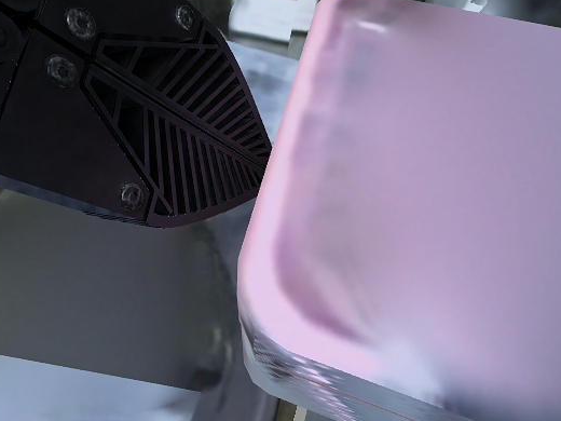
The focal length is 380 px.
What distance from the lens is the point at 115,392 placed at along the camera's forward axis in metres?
0.162

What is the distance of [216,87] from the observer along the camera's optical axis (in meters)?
0.095

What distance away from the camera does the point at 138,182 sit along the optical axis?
78mm

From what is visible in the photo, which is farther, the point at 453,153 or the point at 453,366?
the point at 453,153

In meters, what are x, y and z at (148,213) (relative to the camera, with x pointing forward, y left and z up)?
(0.081, 0.029, -0.001)

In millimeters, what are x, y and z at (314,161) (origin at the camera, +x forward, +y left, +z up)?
(79, -7, 10)

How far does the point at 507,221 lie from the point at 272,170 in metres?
0.048

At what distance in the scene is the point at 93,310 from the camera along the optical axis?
0.183 metres

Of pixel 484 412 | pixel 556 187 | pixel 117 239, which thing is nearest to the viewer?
pixel 484 412

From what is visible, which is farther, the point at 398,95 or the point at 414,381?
the point at 398,95

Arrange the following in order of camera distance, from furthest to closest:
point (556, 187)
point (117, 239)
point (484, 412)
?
point (117, 239) > point (556, 187) > point (484, 412)

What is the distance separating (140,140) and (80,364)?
14.1cm

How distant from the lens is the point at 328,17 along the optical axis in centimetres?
10.6

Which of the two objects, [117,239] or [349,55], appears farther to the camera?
[117,239]

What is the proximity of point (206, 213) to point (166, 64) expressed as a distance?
0.035 m

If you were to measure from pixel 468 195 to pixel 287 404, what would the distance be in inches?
8.89

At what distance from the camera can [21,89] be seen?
59 millimetres

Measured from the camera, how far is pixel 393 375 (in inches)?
2.30

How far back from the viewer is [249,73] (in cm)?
25.4

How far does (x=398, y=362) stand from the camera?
2.34 inches

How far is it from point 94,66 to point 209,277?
0.142 m

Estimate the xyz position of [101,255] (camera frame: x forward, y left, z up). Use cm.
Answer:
(19.6, 9.4, -2.3)

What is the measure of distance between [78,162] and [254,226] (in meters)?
0.034
